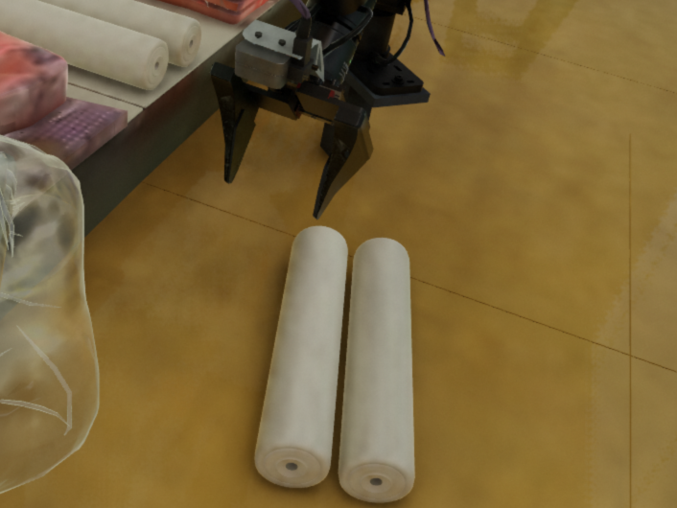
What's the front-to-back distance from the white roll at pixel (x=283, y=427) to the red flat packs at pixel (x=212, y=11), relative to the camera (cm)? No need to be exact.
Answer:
47
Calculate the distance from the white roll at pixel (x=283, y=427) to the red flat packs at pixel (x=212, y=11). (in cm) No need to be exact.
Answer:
69
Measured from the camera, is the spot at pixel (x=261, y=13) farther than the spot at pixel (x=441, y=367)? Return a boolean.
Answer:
true
